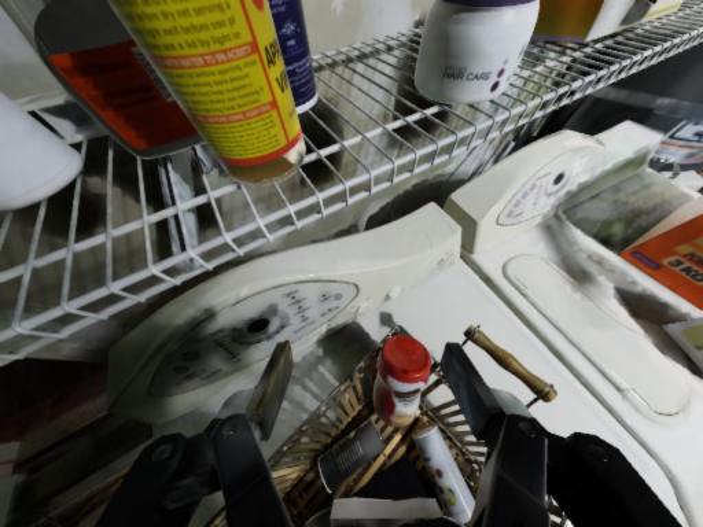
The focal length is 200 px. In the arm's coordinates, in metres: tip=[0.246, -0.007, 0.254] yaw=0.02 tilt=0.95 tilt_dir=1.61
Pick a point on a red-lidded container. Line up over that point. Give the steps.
Red-lidded container: pixel (387, 395)
Where the gripper would land: (361, 364)
Error right in the picture ≈ 0.033 m
Error up in the picture ≈ -0.044 m
Picture right, in the arm's axes = (cos(yaw), sin(yaw)) = (cos(0.02), sin(0.02)) = (1.000, 0.020)
Picture up, in the arm's axes = (-sin(yaw), cos(yaw)) = (-0.020, 1.000)
Move = error right × picture right + error up × picture up = 0.033 × (1.000, 0.020) + (-0.044) × (-0.020, 1.000) = (0.034, -0.043) m
Goal = tip + move = (0.246, -0.007) + (0.034, -0.043) = (0.280, -0.050) m
Length of the move = √(0.034² + (-0.043)²) = 0.055 m
Lined up already (within 0.02 m)? 0.055 ≥ 0.02, so no
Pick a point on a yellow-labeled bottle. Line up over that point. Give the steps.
Yellow-labeled bottle: pixel (250, 136)
Where the gripper would land: (361, 364)
Error right in the picture ≈ -0.071 m
Error up in the picture ≈ 0.111 m
Picture right, in the arm's axes = (cos(yaw), sin(yaw)) = (cos(0.02), sin(0.02)) = (1.000, 0.020)
Picture up, in the arm's axes = (-sin(yaw), cos(yaw)) = (-0.020, 1.000)
Move = error right × picture right + error up × picture up = -0.071 × (1.000, 0.020) + 0.111 × (-0.020, 1.000) = (-0.073, 0.110) m
Goal = tip + move = (0.246, -0.007) + (-0.073, 0.110) = (0.173, 0.103) m
Length of the move = √((-0.073)² + 0.110²) = 0.132 m
Lined up already (within 0.02 m)? 0.132 ≥ 0.02, so no
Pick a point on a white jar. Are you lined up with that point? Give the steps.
White jar: pixel (459, 43)
Where the gripper would land: (361, 364)
Error right in the picture ≈ 0.092 m
Error up in the picture ≈ 0.236 m
Picture right, in the arm's axes = (cos(yaw), sin(yaw)) = (cos(0.02), sin(0.02)) = (1.000, 0.020)
Picture up, in the arm's axes = (-sin(yaw), cos(yaw)) = (-0.020, 1.000)
Move = error right × picture right + error up × picture up = 0.092 × (1.000, 0.020) + 0.236 × (-0.020, 1.000) = (0.087, 0.238) m
Goal = tip + move = (0.246, -0.007) + (0.087, 0.238) = (0.333, 0.231) m
Length of the move = √(0.087² + 0.238²) = 0.253 m
Lined up (within 0.02 m)? 0.253 ≥ 0.02, so no
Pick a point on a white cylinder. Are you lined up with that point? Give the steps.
White cylinder: pixel (453, 490)
Where the gripper would land: (361, 364)
Error right in the picture ≈ 0.113 m
Error up in the picture ≈ -0.147 m
Picture right, in the arm's axes = (cos(yaw), sin(yaw)) = (cos(0.02), sin(0.02)) = (1.000, 0.020)
Picture up, in the arm's axes = (-sin(yaw), cos(yaw)) = (-0.020, 1.000)
Move = error right × picture right + error up × picture up = 0.113 × (1.000, 0.020) + (-0.147) × (-0.020, 1.000) = (0.116, -0.145) m
Goal = tip + move = (0.246, -0.007) + (0.116, -0.145) = (0.362, -0.152) m
Length of the move = √(0.116² + (-0.145)²) = 0.186 m
Lined up (within 0.02 m)? 0.186 ≥ 0.02, so no
